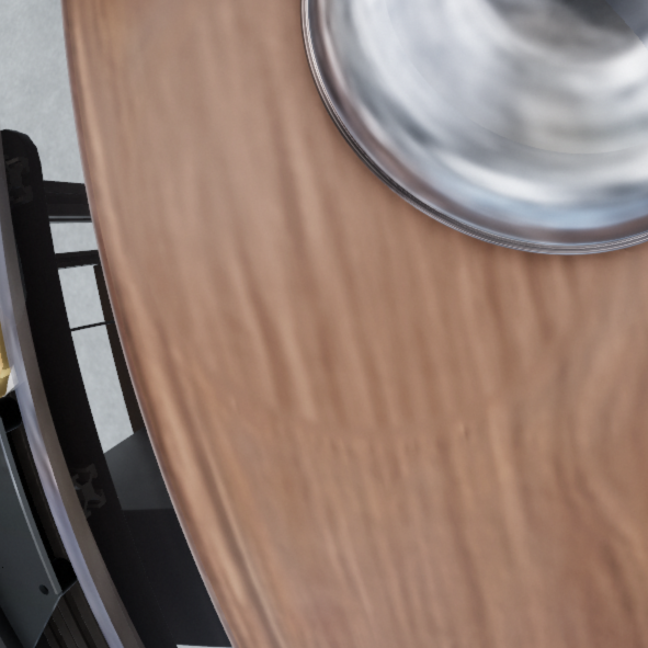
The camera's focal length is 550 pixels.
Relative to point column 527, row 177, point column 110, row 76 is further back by 2.3cm.
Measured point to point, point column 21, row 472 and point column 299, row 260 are 17.2cm apart.
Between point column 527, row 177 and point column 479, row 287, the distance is 2.2cm.
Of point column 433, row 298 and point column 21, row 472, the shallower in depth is point column 433, row 298.
